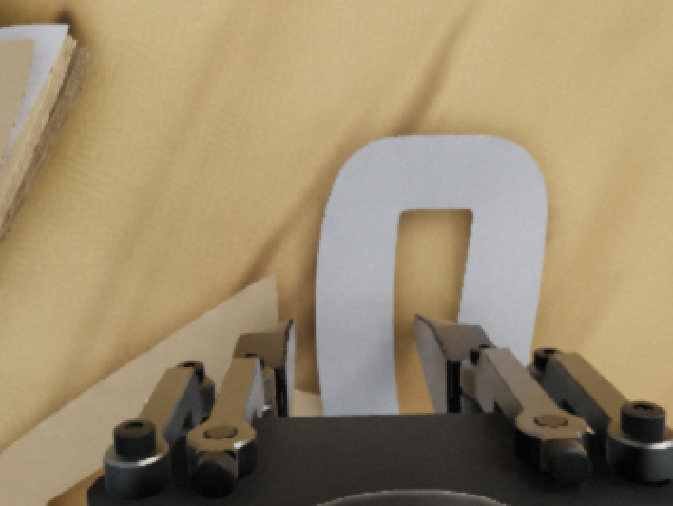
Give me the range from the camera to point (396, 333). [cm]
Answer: roughly 23.9 cm
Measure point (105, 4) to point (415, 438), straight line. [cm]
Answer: roughly 15.5 cm
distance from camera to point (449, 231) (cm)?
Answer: roughly 23.2 cm
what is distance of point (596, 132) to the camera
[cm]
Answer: roughly 22.6 cm
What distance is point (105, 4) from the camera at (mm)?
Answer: roughly 219 mm
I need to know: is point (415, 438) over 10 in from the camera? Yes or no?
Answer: no
